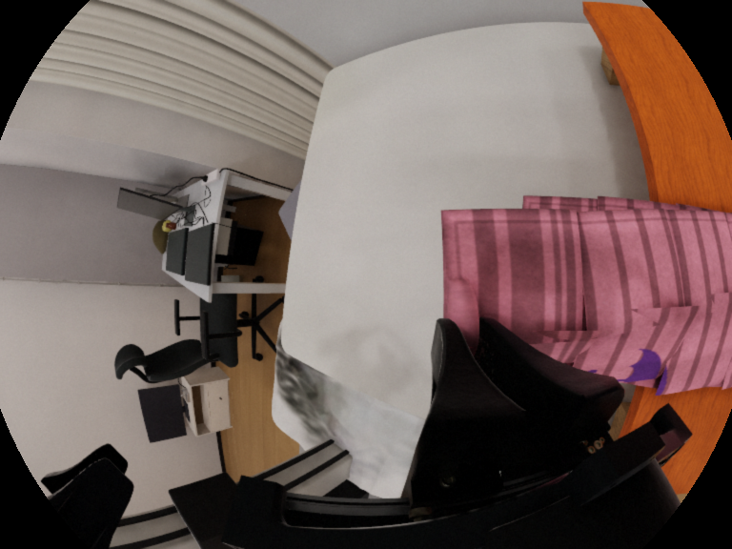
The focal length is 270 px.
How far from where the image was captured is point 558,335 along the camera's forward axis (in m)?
0.113

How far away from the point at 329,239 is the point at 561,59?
467mm

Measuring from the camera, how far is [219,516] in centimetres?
35.8

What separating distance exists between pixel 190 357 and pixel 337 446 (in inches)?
42.29

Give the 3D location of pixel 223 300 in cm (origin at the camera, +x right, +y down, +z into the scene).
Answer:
(-76.6, 14.1, 130.1)

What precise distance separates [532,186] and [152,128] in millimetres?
1416

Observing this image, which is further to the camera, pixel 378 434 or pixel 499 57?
pixel 378 434

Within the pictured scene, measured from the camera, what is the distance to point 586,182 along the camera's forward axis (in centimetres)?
21.9

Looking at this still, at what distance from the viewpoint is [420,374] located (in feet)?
1.096

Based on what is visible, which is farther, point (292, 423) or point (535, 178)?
point (292, 423)

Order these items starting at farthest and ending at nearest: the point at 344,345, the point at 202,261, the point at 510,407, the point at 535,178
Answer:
the point at 202,261 → the point at 344,345 → the point at 535,178 → the point at 510,407

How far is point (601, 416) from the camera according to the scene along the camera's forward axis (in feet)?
0.155

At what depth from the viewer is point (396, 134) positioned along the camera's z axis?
0.370m

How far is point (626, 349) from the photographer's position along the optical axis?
0.108m

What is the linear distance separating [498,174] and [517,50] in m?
0.219

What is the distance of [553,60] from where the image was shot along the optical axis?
8.70 inches

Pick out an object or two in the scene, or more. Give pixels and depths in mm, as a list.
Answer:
- screen (131, 199): 910 mm
- dark rectangular slab (198, 263): 1084 mm
- chair (224, 340): 1294 mm

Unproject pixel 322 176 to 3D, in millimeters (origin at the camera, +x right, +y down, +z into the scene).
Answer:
(-78, -176, 458)
